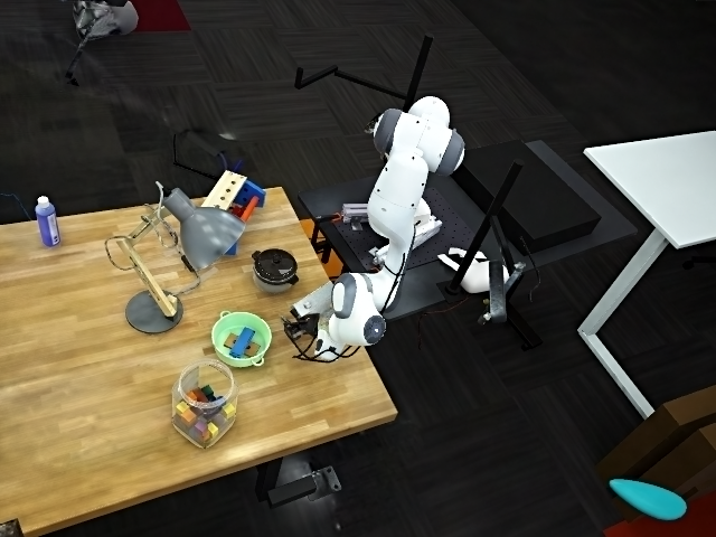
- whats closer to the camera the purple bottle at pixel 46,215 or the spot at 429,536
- the purple bottle at pixel 46,215
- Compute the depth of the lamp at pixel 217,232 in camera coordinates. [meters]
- 1.34 m
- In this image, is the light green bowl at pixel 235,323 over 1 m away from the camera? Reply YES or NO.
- YES
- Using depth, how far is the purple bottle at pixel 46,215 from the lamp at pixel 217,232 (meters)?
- 0.66 m
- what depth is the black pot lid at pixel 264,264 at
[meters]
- 1.82 m
